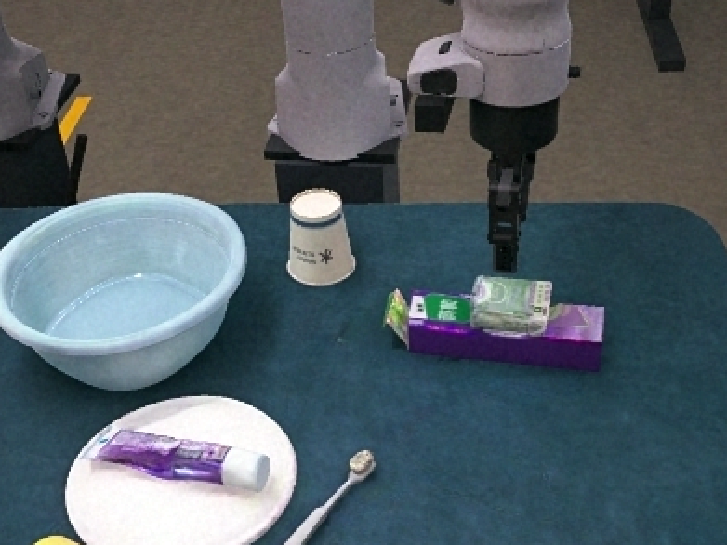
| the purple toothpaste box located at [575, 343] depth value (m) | 1.072 |
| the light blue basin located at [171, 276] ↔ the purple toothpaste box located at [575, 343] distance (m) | 0.447 |
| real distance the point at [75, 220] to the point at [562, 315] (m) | 0.524 |
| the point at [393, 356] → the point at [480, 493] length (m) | 0.196 |
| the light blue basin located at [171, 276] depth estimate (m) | 1.229 |
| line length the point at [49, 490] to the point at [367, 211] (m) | 0.518 |
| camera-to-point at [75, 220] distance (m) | 1.193 |
